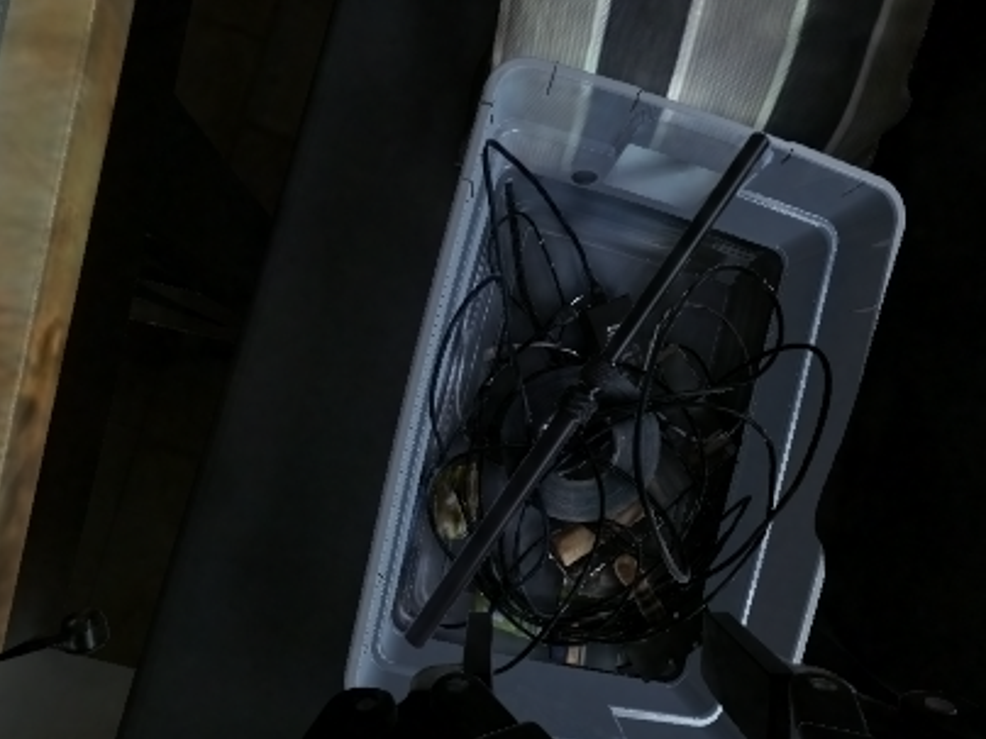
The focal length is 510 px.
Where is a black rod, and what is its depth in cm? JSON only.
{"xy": [567, 420], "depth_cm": 46.6}
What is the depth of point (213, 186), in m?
0.42
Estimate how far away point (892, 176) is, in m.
0.49
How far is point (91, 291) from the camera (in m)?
0.31
